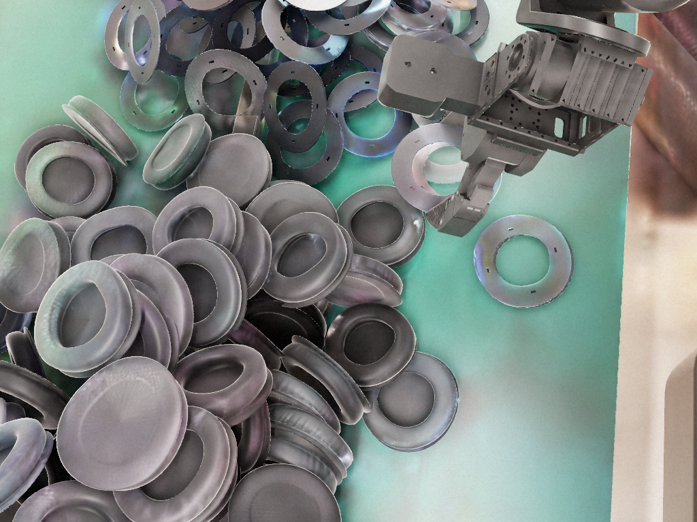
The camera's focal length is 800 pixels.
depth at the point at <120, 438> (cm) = 57.9
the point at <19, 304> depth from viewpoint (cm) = 78.2
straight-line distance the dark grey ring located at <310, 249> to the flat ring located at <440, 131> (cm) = 18.1
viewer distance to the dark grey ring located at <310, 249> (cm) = 76.6
